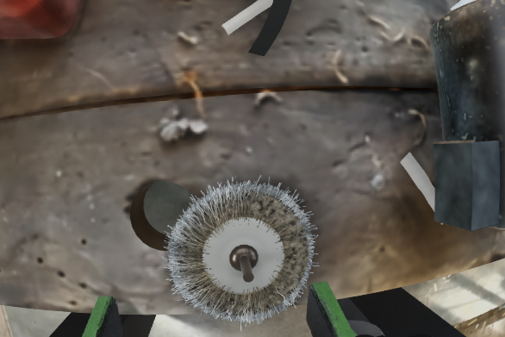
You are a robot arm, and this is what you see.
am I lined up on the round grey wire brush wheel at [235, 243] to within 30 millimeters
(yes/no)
Yes.
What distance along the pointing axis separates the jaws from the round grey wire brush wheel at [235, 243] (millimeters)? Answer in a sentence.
In the pointing direction, the distance still to close between the jaws and the round grey wire brush wheel at [235, 243] is 54 millimeters.
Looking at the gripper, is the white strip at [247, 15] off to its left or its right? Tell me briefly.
The white strip at [247, 15] lies to the gripper's right.
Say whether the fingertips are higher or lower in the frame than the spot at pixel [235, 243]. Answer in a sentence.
The fingertips are lower in the frame.
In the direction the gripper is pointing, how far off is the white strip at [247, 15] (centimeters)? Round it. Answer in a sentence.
Counting only the direction the gripper points, the white strip at [247, 15] is ahead of the jaw tips by 10 centimeters.
